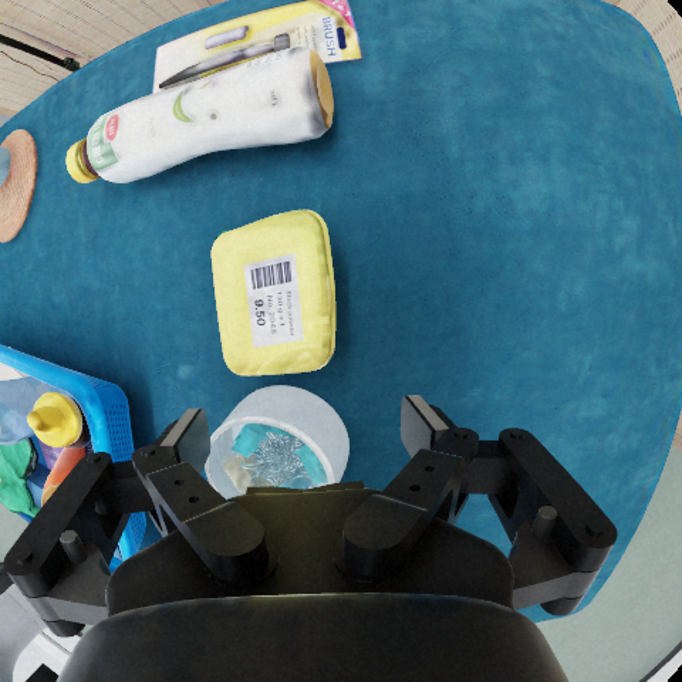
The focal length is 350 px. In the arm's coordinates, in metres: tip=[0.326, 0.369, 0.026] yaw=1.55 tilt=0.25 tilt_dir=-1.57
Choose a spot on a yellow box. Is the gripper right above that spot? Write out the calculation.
Yellow box: at (260, 260)
Going straight down, the gripper lands at: (340, 353)
Error right in the image: about -0.035 m
Error up in the image: about 0.071 m
Image right, in the arm's axes = (cos(yaw), sin(yaw)) = (cos(1.55), sin(1.55)) = (0.021, 1.000)
Image up, in the arm's axes = (-sin(yaw), cos(yaw)) = (-1.000, 0.021)
Move = error right * image right + error up * image up = -0.035 * (0.021, 1.000) + 0.071 * (-1.000, 0.021) = (-0.072, -0.034) m
New position = tip + move = (0.326, 0.369) + (-0.072, -0.034) = (0.254, 0.335) m
Length of the move = sqrt((-0.072)^2 + (-0.034)^2) = 0.080 m
Lined up (within 0.02 m)? 0.080 >= 0.02, so no
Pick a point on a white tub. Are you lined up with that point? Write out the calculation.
White tub: at (282, 398)
Going straight down, the gripper lands at: (340, 353)
Error right in the image: about -0.040 m
Error up in the image: about -0.027 m
Image right, in the arm's axes = (cos(yaw), sin(yaw)) = (cos(1.55), sin(1.55)) = (0.021, 1.000)
Image up, in the arm's axes = (-sin(yaw), cos(yaw)) = (-1.000, 0.021)
Move = error right * image right + error up * image up = -0.040 * (0.021, 1.000) + (-0.027) * (-1.000, 0.021) = (0.026, -0.041) m
New position = tip + move = (0.326, 0.369) + (0.026, -0.041) = (0.352, 0.328) m
Length of the move = sqrt(0.026^2 + (-0.041)^2) = 0.049 m
Lined up (within 0.02 m)? 0.049 >= 0.02, so no
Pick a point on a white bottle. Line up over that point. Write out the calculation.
White bottle: at (171, 128)
Going straight down, the gripper lands at: (340, 353)
Error right in the image: about -0.096 m
Error up in the image: about 0.171 m
Image right, in the arm's axes = (cos(yaw), sin(yaw)) = (cos(1.55), sin(1.55)) = (0.021, 1.000)
Image up, in the arm's axes = (-sin(yaw), cos(yaw)) = (-1.000, 0.021)
Move = error right * image right + error up * image up = -0.096 * (0.021, 1.000) + 0.171 * (-1.000, 0.021) = (-0.173, -0.092) m
New position = tip + move = (0.326, 0.369) + (-0.173, -0.092) = (0.153, 0.277) m
Length of the move = sqrt((-0.173)^2 + (-0.092)^2) = 0.196 m
Lined up to begin with (within 0.02 m)? 0.196 >= 0.02, so no
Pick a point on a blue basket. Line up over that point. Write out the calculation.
Blue basket: at (91, 394)
Going straight down, the gripper lands at: (340, 353)
Error right in the image: about -0.185 m
Error up in the image: about -0.016 m
Image right, in the arm's axes = (cos(yaw), sin(yaw)) = (cos(1.55), sin(1.55)) = (0.021, 1.000)
Image up, in the arm's axes = (-sin(yaw), cos(yaw)) = (-1.000, 0.021)
Move = error right * image right + error up * image up = -0.185 * (0.021, 1.000) + (-0.016) * (-1.000, 0.021) = (0.012, -0.185) m
New position = tip + move = (0.326, 0.369) + (0.012, -0.185) = (0.338, 0.184) m
Length of the move = sqrt(0.012^2 + (-0.185)^2) = 0.185 m
Lined up to begin with (within 0.02 m)? 0.185 >= 0.02, so no
